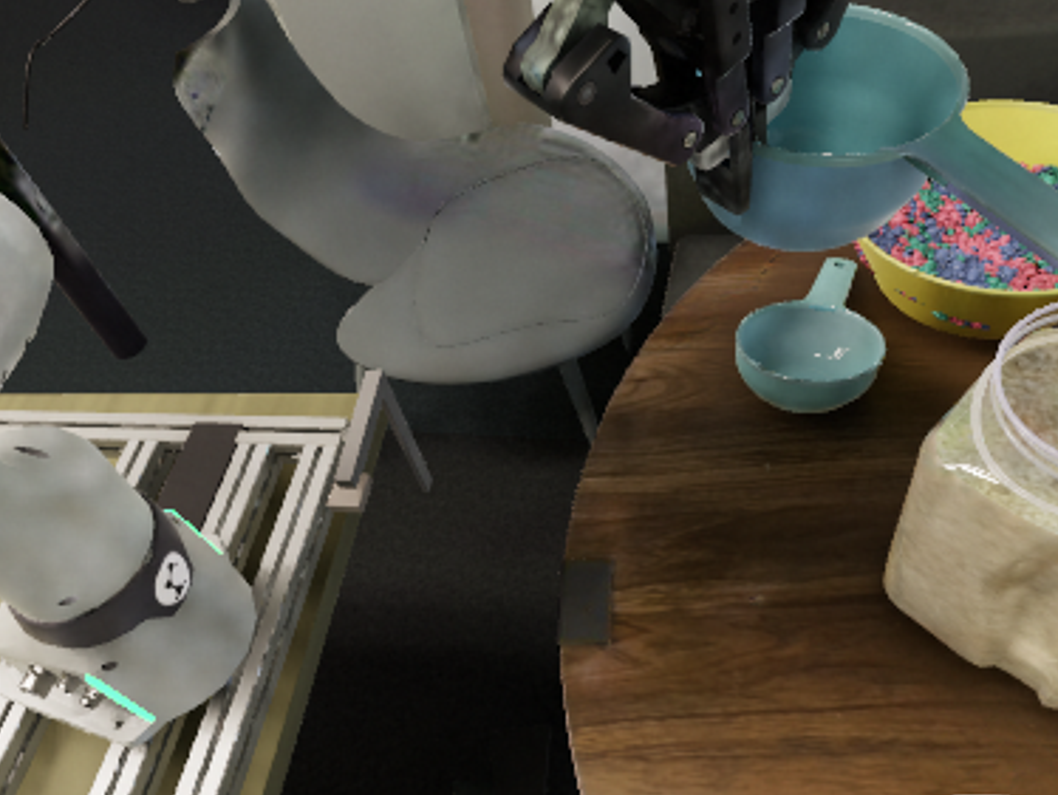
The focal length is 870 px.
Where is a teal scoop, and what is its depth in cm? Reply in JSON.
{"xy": [841, 182], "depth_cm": 27.0}
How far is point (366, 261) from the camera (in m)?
1.66
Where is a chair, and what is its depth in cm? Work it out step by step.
Position in the image: (417, 219)
Opposite edges: (215, 148), (636, 342)
Size in the image = sqrt((636 - 215)**2 + (342 - 148)**2) = 464 px
True size ~ 95.3 cm
Distance from the camera = focal length * true size / size in the image = 870 * 95.3 / 464 = 178.7 cm
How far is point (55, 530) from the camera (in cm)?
53.2
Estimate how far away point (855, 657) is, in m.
0.42
